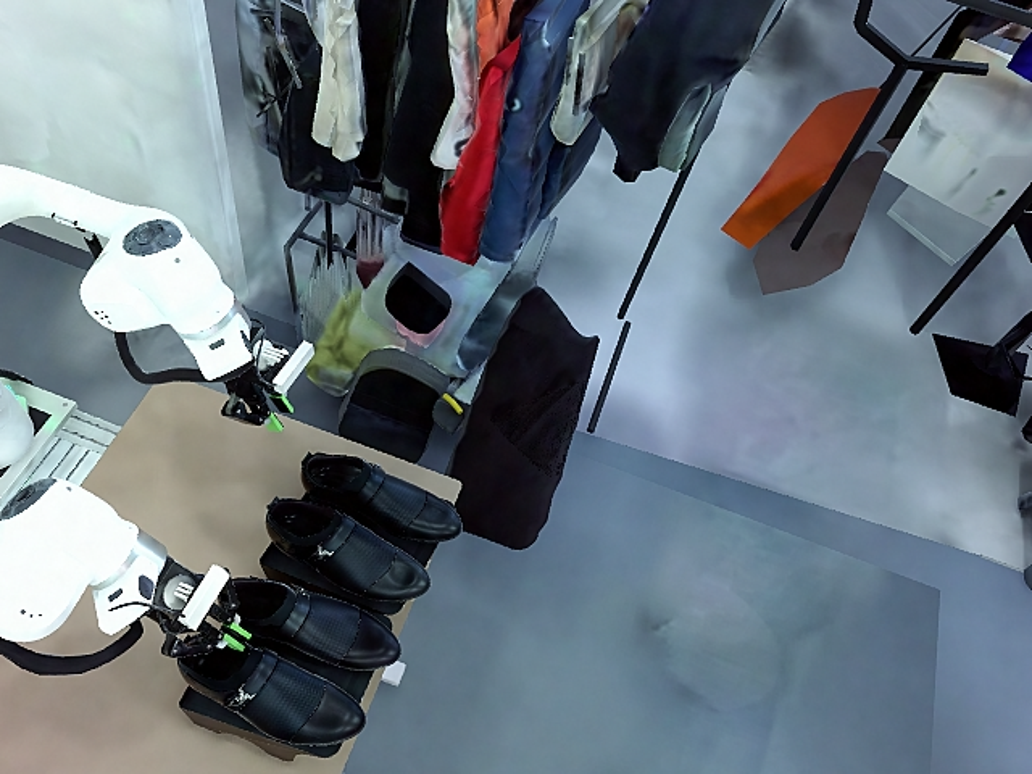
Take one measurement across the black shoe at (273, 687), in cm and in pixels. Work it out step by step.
Actual size ~ 9.5 cm
Endpoints: (253, 725), (287, 661)
Apparent size = sqrt((287 - 253)**2 + (725 - 661)**2) = 72 px
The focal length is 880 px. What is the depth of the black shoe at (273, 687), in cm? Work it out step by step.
Depth = focal length * actual size / apparent size = 880 * 9.5 / 72 = 116.1 cm
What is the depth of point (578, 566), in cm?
250.7
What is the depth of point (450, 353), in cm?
263.6
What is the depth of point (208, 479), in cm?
153.1
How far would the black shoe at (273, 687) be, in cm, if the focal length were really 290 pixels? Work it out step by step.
Depth = focal length * actual size / apparent size = 290 * 9.5 / 72 = 38.3 cm
